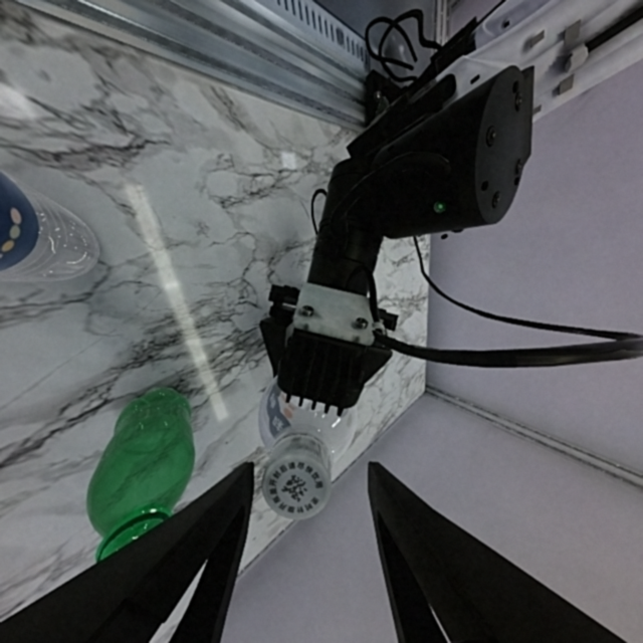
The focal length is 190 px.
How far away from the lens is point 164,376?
22.2cm

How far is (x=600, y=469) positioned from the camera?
0.429 m

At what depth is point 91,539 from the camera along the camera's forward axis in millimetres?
208

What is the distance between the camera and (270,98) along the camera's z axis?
239mm

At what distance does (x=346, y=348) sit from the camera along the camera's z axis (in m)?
0.081

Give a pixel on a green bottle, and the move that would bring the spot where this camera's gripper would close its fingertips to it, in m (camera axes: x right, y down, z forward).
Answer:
(130, 496), offset (-0.117, 0.041, 0.036)

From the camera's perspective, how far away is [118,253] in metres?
0.184

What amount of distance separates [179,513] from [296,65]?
1.468 ft

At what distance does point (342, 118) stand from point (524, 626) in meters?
0.485

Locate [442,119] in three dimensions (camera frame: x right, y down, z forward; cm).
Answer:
(5.3, -8.9, 8.3)

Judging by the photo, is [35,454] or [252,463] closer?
[252,463]

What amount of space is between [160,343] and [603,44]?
0.393 metres

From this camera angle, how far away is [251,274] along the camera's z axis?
0.857 feet

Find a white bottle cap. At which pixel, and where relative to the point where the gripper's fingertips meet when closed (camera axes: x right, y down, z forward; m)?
(292, 467), offset (-0.009, -0.008, -0.003)

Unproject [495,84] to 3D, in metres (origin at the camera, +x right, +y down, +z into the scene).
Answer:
(0.065, -0.088, 0.070)

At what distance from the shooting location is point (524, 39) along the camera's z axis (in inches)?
4.20

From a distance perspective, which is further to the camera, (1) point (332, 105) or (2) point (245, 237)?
(1) point (332, 105)

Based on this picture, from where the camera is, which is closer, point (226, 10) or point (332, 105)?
point (226, 10)

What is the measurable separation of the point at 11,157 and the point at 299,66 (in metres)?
0.325
